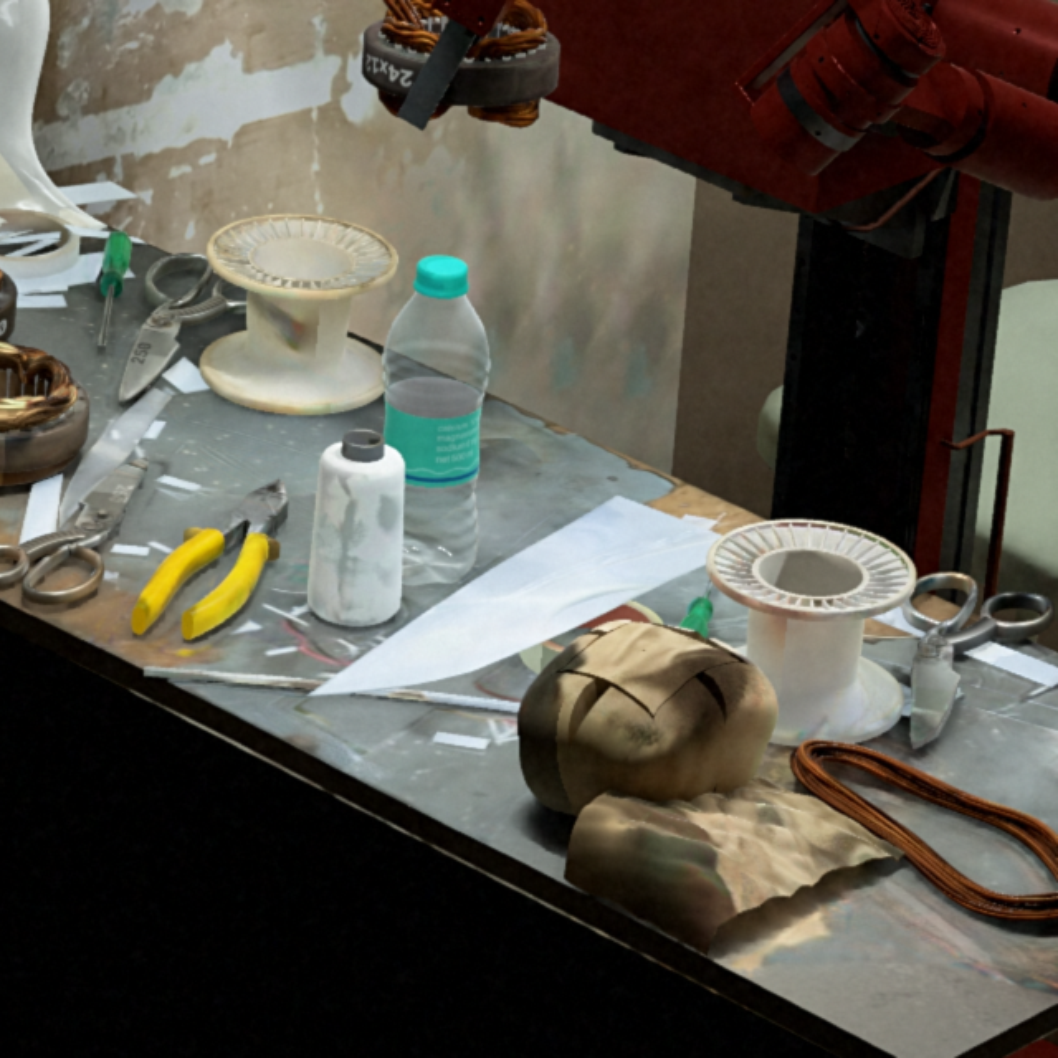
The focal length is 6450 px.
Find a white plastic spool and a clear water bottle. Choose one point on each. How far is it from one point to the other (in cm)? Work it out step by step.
White plastic spool: at (817, 572), depth ≈ 421.0 cm
Clear water bottle: at (450, 395), depth ≈ 426.2 cm
Difference across the image ≈ 26.5 cm
Depth difference = 426.2 - 421.0 = 5.2 cm
Straight-line distance = √(difference across the image² + depth difference²) = √(26.5² + 5.2²) = 27.0 cm
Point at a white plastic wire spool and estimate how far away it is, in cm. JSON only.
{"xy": [309, 352], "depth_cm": 458.6}
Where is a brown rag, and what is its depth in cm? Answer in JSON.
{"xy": [729, 857], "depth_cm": 394.2}
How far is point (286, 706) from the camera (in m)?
4.17
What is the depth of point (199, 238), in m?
5.15
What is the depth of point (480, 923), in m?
4.06
